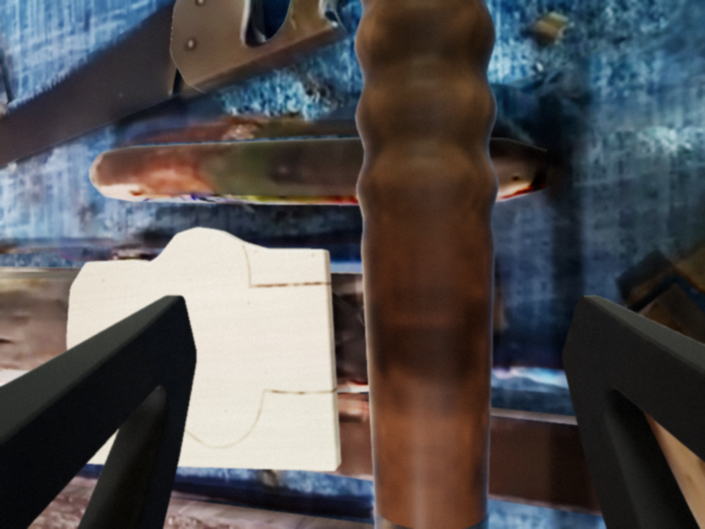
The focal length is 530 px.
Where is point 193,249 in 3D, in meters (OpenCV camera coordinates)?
(-0.099, -0.009, 0.328)

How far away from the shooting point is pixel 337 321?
0.32 m

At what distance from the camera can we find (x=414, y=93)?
0.11 meters

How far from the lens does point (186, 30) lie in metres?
0.38

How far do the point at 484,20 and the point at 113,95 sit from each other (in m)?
0.37

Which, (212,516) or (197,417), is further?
(212,516)

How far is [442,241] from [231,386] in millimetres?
238

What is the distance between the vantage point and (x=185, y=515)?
374mm

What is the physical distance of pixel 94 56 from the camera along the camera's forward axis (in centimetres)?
41.7

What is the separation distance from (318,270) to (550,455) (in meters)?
0.17

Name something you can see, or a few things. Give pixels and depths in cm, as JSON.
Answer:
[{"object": "sickle", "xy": [434, 441], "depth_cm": 11.3}, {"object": "handsaw", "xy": [114, 89], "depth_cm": 41.0}, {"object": "rounded wooden stick", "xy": [187, 169], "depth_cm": 35.1}]

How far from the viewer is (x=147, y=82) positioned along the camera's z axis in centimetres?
39.9

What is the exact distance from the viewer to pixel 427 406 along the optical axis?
0.11m

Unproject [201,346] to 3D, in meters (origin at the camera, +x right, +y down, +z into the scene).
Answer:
(-0.093, 0.050, 0.324)

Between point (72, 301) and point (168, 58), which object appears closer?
point (72, 301)

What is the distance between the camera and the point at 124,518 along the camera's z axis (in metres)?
0.07

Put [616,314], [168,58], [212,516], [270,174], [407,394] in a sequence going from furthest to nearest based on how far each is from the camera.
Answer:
1. [168,58]
2. [212,516]
3. [270,174]
4. [407,394]
5. [616,314]

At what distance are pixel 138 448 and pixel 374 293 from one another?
2.39 inches
